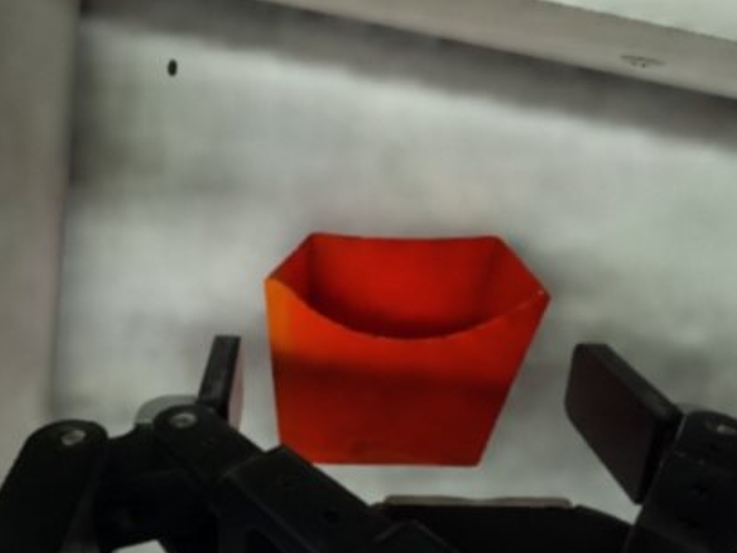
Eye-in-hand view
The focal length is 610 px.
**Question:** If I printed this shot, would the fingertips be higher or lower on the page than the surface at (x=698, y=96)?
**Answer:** Lower

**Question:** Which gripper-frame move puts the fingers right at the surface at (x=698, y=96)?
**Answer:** 8.7 cm right, 6.6 cm up and 2.8 cm forward

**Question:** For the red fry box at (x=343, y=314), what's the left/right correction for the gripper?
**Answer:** 1.4 cm left

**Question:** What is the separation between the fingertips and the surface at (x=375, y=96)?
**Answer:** About 7.1 cm

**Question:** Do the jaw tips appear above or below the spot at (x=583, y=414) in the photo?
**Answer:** Above

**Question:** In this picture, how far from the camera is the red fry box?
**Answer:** About 19.3 cm

